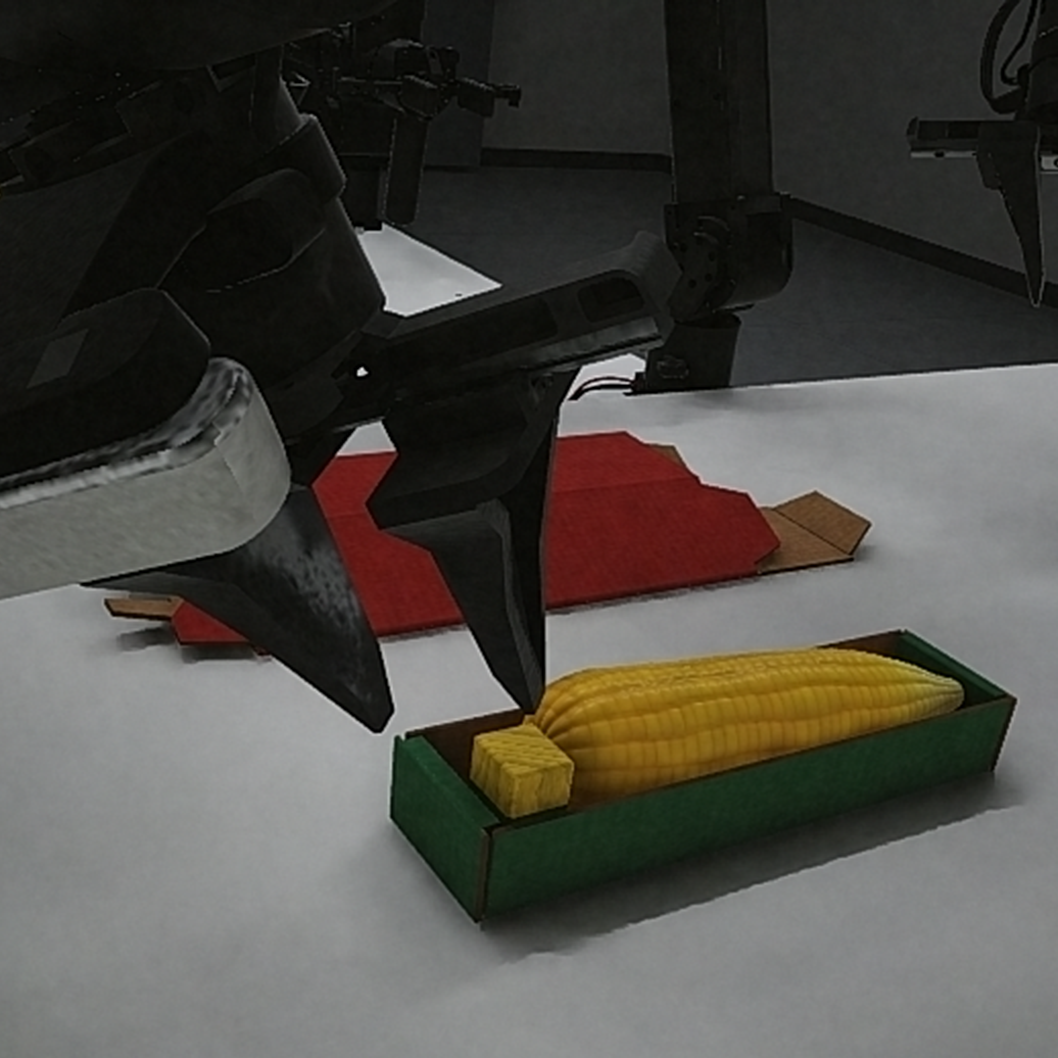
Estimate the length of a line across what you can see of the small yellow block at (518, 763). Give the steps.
Physical size ≈ 2.8 cm
Edge pixels: (509, 729), (532, 818)
Size in the image = √((532 - 509)² + (818 - 729)²) = 92 px
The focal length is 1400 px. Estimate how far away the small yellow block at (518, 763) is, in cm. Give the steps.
Depth = focal length × physical size / size in the image = 1400 × 2.8 / 92 = 42.6 cm
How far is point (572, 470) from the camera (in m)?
0.691
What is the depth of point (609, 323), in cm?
25.3
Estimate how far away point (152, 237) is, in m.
0.224
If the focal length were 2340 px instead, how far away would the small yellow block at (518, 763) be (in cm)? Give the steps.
Depth = focal length × physical size / size in the image = 2340 × 2.8 / 92 = 71.2 cm
